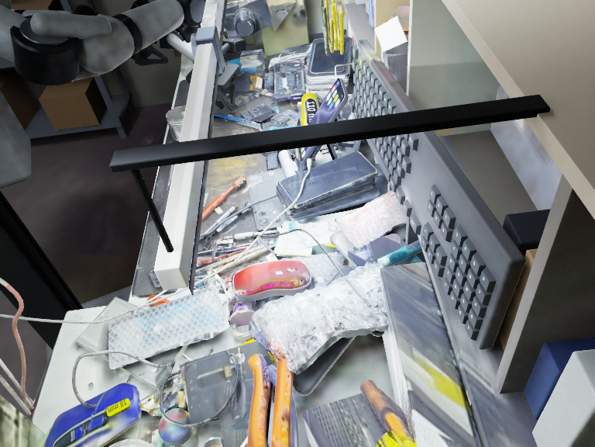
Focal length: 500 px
Checking: how far is the orange pliers at (258, 367) from the red toothbrush at (208, 209)?
(1) 13.3 cm (2) 22.7 cm (3) 38.9 cm
3
In this picture, how far from the camera is the red computer mouse at (275, 280)?
(1) 71.3 cm (2) 112.8 cm
1
What's the depth to the red toothbrush at (208, 209)?
(1) 128.6 cm (2) 90.4 cm
2
Guess how far the orange pliers at (258, 367) is from the lens.
(1) 58.7 cm (2) 38.6 cm
1
Given 45 cm, is the dark grey keyboard at (424, 189) nearer the camera than that?
(1) No (2) Yes
1
